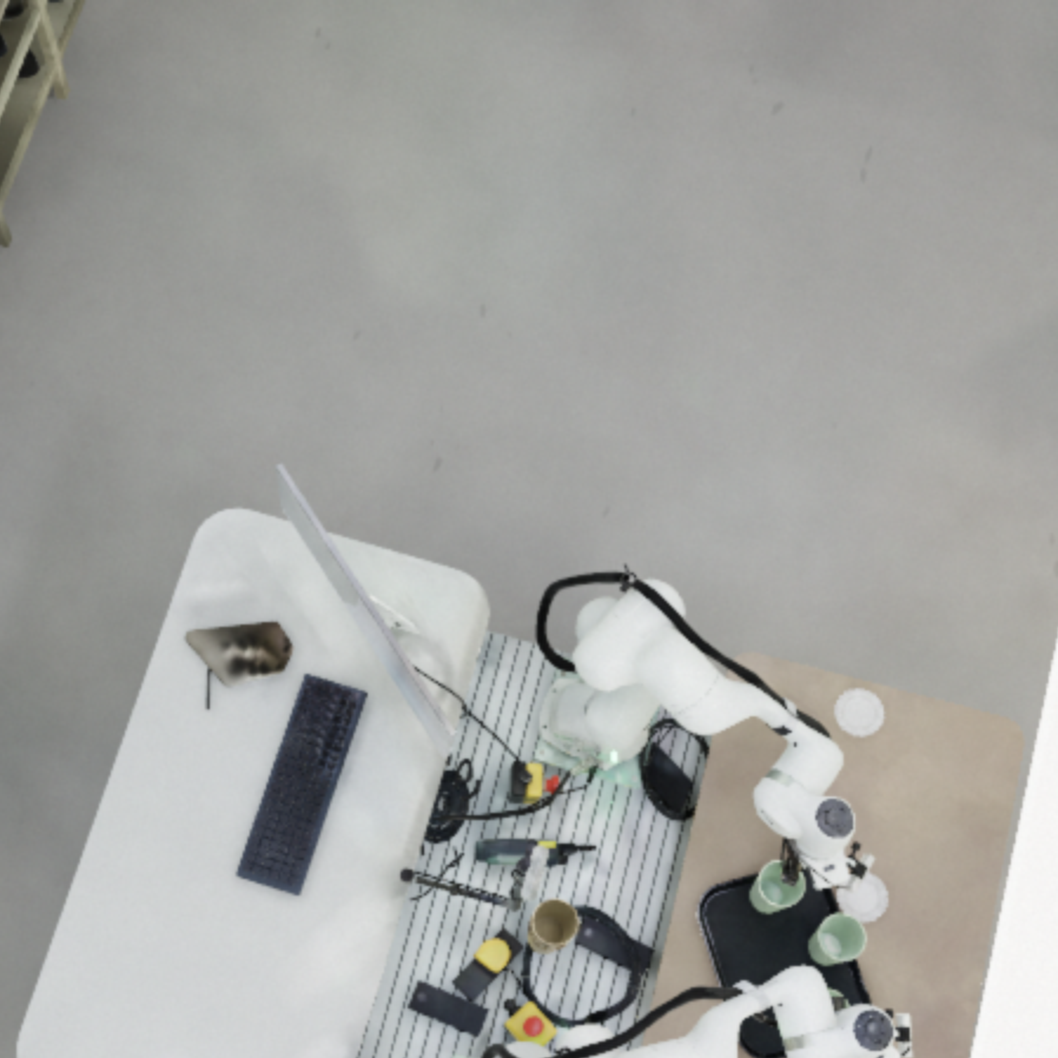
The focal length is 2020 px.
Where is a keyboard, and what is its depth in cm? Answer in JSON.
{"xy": [276, 830], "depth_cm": 406.2}
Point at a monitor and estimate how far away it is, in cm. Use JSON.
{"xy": [312, 533], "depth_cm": 390.1}
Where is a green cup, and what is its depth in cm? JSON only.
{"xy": [837, 946], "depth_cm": 389.9}
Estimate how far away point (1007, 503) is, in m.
5.127
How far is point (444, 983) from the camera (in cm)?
404.4
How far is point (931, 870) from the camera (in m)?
3.949
